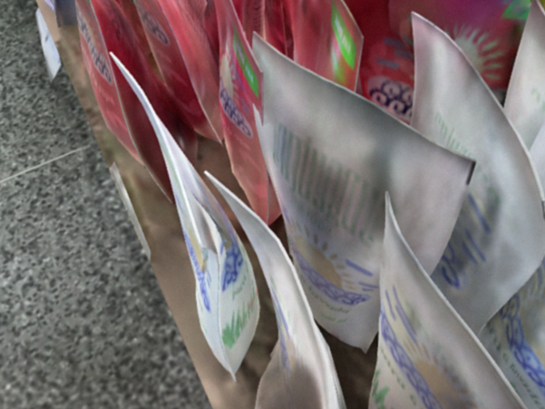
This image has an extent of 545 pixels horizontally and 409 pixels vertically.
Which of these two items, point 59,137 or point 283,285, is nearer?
point 283,285

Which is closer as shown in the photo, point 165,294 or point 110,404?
point 165,294

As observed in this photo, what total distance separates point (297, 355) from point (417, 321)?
0.041m

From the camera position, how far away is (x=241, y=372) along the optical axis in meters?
0.355

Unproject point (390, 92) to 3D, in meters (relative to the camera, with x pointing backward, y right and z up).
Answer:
(-0.330, 0.062, 0.059)

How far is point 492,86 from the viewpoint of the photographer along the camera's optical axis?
0.934ft

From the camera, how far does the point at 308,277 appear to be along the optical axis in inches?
12.45

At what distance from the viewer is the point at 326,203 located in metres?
0.251

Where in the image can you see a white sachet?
[223, 288]

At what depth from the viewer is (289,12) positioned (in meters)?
0.341

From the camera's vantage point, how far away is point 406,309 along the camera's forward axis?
0.213m

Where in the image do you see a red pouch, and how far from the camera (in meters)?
(234,112), 0.313 meters

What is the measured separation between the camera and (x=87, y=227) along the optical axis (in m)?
1.420

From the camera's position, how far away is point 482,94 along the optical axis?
0.214 metres

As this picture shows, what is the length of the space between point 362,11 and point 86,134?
1354mm

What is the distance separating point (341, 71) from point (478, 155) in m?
0.072

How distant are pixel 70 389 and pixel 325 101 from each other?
1162mm

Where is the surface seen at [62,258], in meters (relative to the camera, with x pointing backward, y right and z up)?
(-1.385, -0.458, -0.116)

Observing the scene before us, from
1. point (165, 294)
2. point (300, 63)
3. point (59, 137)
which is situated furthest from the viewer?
point (59, 137)
